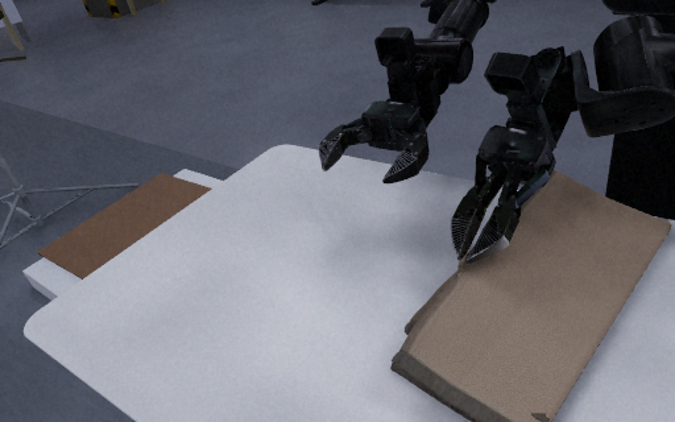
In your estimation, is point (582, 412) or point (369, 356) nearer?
point (582, 412)

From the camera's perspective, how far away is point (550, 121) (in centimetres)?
70.1

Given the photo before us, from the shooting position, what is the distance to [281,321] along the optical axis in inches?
26.78

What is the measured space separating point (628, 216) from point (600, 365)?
0.24 m

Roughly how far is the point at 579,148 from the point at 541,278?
195.5cm

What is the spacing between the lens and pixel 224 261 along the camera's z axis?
80.7 cm

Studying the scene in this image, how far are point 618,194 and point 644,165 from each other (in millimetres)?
90

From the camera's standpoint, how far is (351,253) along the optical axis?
2.531 ft

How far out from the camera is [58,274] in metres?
2.06

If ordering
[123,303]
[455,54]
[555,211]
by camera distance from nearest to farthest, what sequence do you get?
[555,211]
[123,303]
[455,54]

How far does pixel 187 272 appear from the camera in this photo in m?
0.80

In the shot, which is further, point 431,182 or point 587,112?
point 431,182

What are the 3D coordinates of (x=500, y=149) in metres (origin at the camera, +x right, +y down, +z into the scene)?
(0.202, -0.076, 0.642)

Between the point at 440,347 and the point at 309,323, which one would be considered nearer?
the point at 440,347

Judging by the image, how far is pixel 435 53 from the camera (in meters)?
0.86

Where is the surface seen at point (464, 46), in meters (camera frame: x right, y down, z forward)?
(0.210, -0.271, 0.854)

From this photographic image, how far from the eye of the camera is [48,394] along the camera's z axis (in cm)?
168.3

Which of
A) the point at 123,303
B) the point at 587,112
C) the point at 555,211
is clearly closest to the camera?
the point at 587,112

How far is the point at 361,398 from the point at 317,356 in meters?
0.08

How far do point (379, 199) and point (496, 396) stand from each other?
428 millimetres

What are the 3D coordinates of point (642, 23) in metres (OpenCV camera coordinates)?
(0.358, -0.220, 0.607)

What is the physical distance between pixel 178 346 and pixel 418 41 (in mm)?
616

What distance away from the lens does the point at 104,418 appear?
5.147 ft
